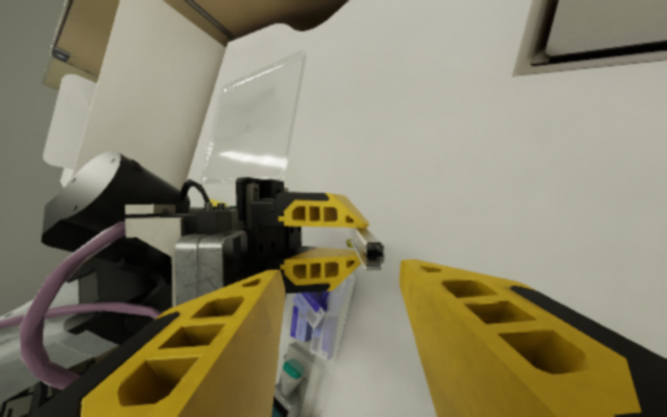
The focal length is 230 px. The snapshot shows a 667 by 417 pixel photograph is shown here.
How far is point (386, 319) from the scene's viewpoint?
0.886 feet

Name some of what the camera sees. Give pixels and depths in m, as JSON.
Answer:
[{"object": "silver stapler", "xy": [375, 249], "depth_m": 0.135}, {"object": "clear organizer lid", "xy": [259, 124], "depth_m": 0.486}]

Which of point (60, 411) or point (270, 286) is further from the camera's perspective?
point (270, 286)

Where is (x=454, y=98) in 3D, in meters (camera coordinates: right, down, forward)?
(0.140, -0.128, 0.272)

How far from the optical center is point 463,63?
0.895 feet

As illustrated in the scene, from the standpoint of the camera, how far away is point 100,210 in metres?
0.152

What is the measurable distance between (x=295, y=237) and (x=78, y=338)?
0.616ft

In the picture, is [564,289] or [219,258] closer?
[219,258]

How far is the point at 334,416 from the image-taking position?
0.285 metres

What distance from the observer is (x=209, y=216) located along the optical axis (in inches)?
4.94

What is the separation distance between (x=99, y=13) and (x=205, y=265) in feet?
3.693

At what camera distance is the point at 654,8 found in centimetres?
19.1

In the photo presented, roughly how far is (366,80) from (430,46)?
91 millimetres

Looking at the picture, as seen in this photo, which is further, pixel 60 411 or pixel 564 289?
pixel 564 289

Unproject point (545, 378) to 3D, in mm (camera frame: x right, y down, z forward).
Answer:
(33, 26, 36)

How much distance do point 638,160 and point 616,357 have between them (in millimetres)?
247

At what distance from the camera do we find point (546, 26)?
0.234m

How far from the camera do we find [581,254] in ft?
0.626
